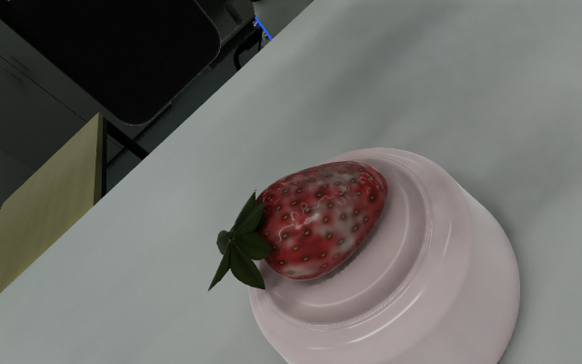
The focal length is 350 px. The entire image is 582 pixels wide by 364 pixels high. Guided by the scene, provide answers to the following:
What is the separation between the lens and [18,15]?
1.83 inches

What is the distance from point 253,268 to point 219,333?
0.115 m

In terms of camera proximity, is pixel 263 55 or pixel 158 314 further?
pixel 263 55

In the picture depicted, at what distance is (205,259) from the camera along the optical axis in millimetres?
264

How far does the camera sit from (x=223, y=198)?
302 millimetres

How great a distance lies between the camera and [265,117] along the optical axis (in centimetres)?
34.7

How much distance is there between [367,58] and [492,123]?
0.142m

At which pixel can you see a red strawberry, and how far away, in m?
(311, 216), 0.121 m

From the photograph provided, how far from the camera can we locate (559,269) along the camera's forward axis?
0.442 ft

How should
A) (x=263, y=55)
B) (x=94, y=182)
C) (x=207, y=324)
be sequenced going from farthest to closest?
(x=94, y=182), (x=263, y=55), (x=207, y=324)

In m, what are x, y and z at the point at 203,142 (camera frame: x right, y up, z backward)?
(-0.099, 0.045, -0.397)

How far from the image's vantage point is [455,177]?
0.606 feet

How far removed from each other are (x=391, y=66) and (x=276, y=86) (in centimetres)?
13.5

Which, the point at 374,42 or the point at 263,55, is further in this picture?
the point at 263,55

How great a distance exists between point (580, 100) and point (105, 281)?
0.379m

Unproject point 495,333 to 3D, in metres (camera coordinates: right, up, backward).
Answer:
(0.072, -0.053, -0.124)

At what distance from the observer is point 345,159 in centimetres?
17.0

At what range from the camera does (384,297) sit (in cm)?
11.8
